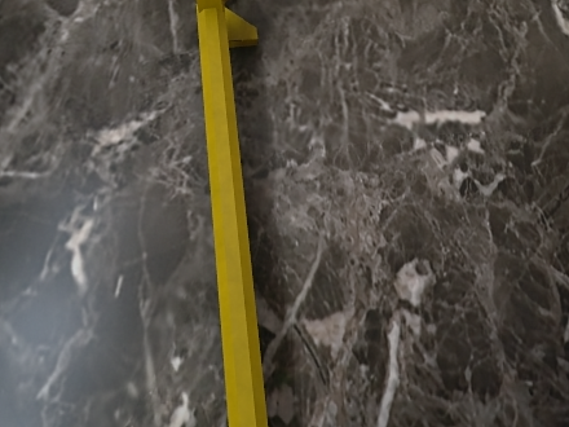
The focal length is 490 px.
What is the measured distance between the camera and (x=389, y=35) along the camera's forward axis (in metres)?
0.219

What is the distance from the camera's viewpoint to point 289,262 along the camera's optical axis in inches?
7.24

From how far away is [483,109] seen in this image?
208 mm

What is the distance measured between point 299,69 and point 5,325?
0.151 meters

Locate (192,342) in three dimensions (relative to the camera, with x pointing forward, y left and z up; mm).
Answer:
(174, 32, -44)

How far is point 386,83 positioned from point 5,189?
0.162 meters

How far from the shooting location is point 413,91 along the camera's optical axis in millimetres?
210

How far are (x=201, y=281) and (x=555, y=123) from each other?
16.1 cm

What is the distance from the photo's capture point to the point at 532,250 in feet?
0.621

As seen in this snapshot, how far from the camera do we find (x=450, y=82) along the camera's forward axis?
21.2cm

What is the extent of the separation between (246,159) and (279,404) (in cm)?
9.0

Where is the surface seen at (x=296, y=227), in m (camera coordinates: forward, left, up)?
(0.188, -0.005, -0.005)

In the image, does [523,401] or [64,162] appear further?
[64,162]

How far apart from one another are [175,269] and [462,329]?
0.105 meters

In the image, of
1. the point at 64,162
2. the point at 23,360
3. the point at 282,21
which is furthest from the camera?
the point at 282,21

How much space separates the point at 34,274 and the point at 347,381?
117mm

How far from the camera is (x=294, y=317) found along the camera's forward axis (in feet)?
0.583

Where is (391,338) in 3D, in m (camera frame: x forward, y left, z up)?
(0.177, -0.037, -0.043)

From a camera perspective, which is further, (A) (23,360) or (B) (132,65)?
(B) (132,65)

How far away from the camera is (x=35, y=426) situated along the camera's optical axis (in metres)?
0.164

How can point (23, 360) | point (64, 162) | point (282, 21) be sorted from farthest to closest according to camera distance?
point (282, 21)
point (64, 162)
point (23, 360)

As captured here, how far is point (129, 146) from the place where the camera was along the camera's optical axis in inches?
7.73

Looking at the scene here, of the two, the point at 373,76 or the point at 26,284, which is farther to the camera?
the point at 373,76
